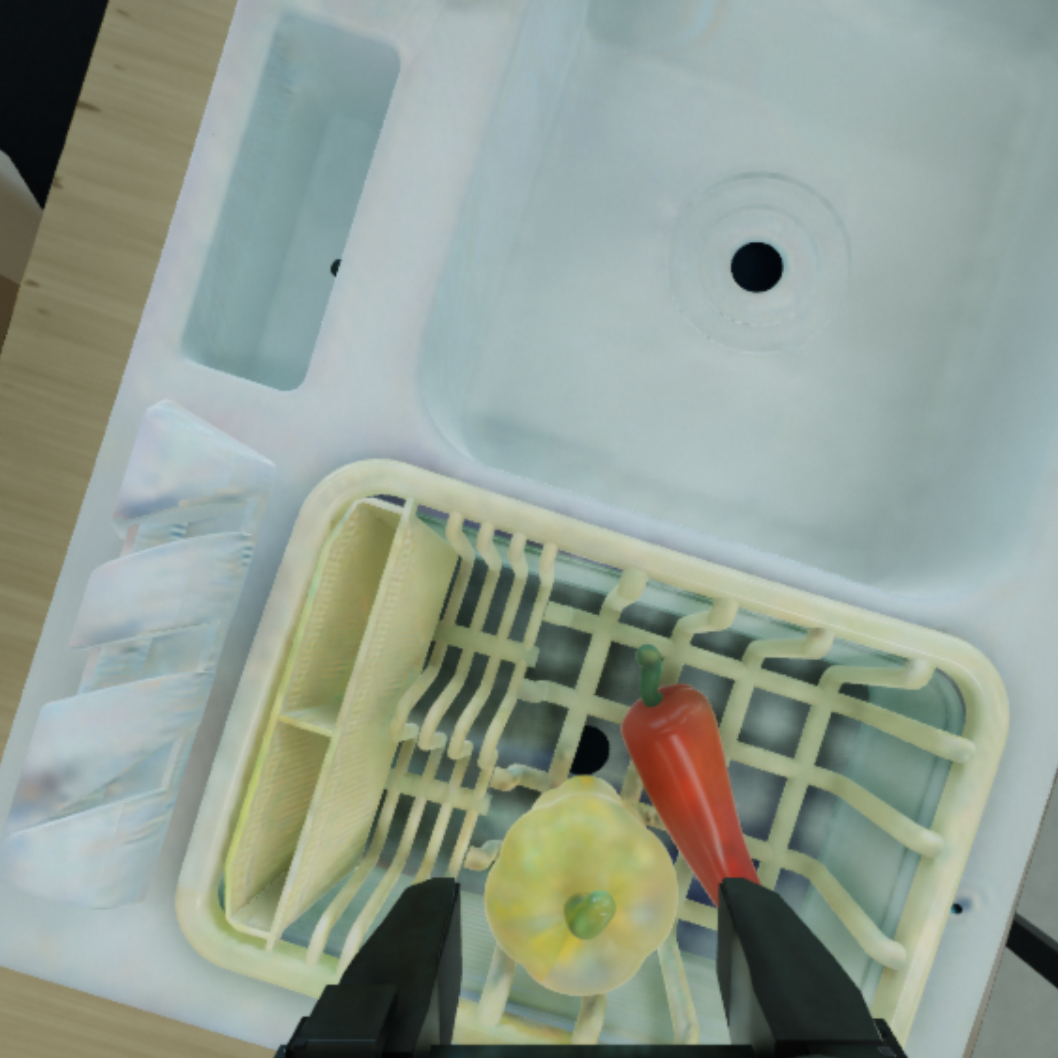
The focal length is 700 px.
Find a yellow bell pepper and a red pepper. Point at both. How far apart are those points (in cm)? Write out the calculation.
Yellow bell pepper: at (577, 839), depth ≈ 16.5 cm
Red pepper: at (711, 837), depth ≈ 20.1 cm
Gap in the image plane ≈ 4.0 cm
Depth gap = 20.1 − 16.5 = 3.6 cm
Total distance = √(gap in the image plane² + depth gap²) = √(4.0² + 3.6²) = 5.4 cm
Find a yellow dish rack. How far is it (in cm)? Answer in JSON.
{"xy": [348, 654], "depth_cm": 19.6}
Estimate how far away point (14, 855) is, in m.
0.158
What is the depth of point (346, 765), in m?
0.179
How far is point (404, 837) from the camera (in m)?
0.210
